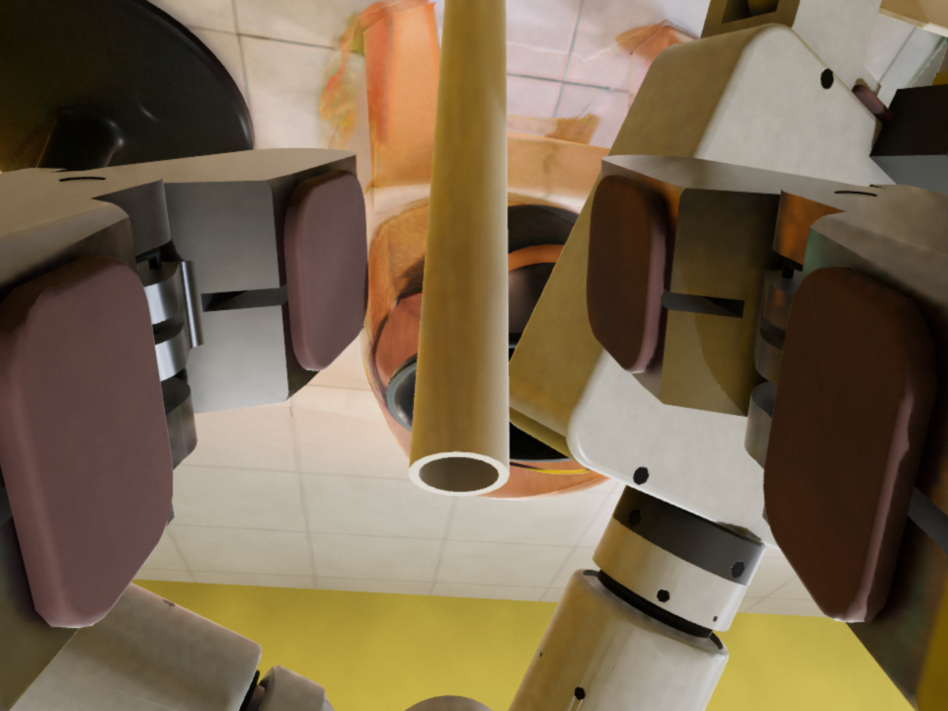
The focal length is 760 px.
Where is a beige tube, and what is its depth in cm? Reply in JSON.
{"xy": [476, 444], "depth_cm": 12.2}
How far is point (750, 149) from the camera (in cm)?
19.8
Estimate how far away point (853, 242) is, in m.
0.069
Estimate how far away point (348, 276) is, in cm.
12.9
